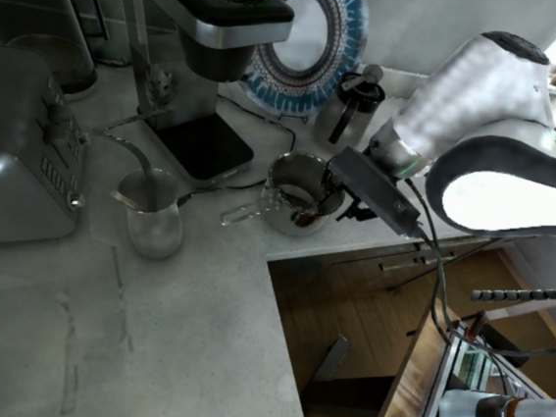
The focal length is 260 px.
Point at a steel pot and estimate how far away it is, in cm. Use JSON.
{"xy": [283, 175], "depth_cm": 64.6}
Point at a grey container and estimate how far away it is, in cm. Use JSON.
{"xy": [153, 240], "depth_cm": 42.3}
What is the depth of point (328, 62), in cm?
78.7
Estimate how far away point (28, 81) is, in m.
0.372
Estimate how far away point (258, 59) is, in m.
0.715
